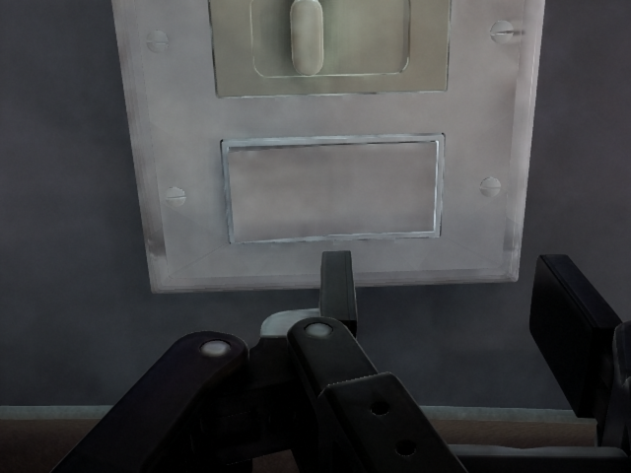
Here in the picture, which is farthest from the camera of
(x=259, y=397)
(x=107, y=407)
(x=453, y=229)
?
(x=453, y=229)

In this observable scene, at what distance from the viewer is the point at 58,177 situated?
21.1cm

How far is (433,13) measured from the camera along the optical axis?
188 mm

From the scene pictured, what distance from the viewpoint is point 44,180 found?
0.693 feet

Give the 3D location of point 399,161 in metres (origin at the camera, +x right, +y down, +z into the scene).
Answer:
(0.025, -0.023, 0.204)

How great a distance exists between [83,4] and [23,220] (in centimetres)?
7.1

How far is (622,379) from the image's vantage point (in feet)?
0.361

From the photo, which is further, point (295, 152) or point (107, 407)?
point (295, 152)

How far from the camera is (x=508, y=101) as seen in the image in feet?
0.651

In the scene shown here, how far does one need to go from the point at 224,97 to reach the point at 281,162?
0.083 ft

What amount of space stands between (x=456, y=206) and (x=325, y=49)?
63 millimetres

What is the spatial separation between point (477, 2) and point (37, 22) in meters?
0.124

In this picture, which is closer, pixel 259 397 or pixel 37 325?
pixel 259 397

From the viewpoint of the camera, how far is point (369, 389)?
100mm

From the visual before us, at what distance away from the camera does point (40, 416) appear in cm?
17.0

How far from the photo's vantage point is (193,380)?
110mm

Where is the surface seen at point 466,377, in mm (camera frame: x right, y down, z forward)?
(54, 51, 242)
